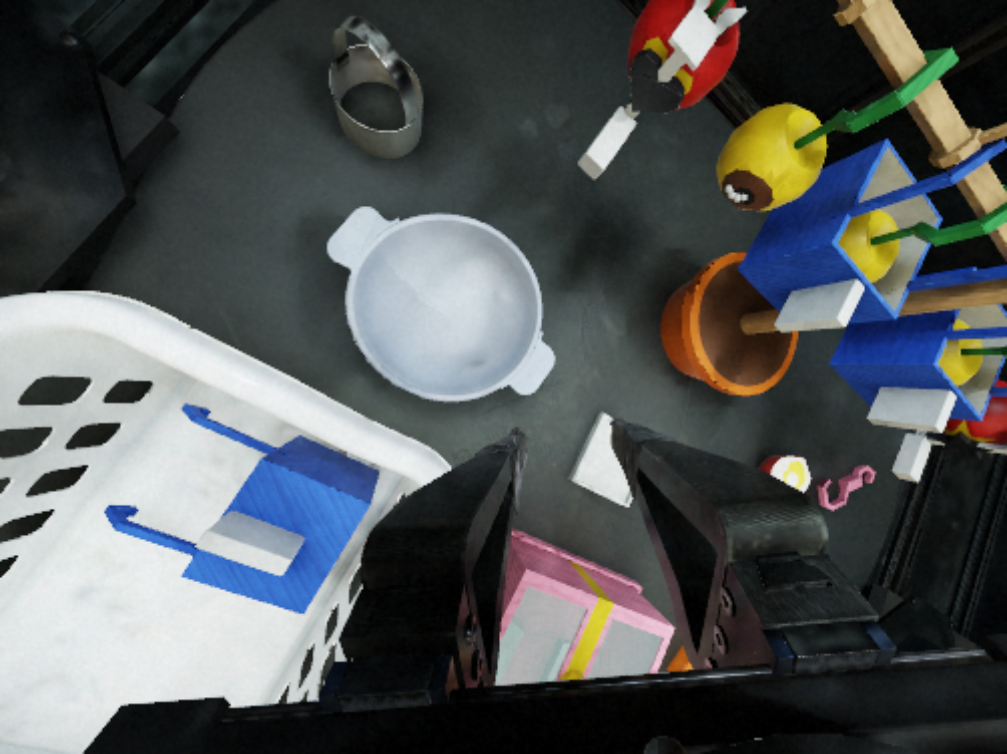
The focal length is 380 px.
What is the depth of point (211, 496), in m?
0.236
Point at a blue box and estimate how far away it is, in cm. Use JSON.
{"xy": [807, 281], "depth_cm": 21.2}
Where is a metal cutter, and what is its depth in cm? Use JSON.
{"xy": [356, 71], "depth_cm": 25.9}
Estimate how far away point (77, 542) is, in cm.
21.5
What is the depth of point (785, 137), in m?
0.173
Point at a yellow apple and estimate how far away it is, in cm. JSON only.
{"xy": [789, 163], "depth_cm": 17.6}
